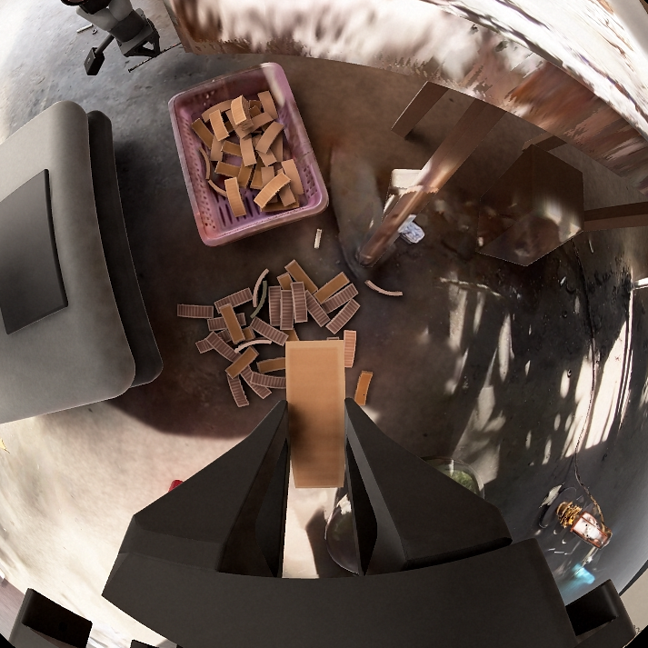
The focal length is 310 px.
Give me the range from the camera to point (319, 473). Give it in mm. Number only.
117

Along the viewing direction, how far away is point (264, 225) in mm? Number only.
447

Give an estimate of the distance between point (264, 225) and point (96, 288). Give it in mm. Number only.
259

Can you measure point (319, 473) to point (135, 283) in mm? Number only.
447

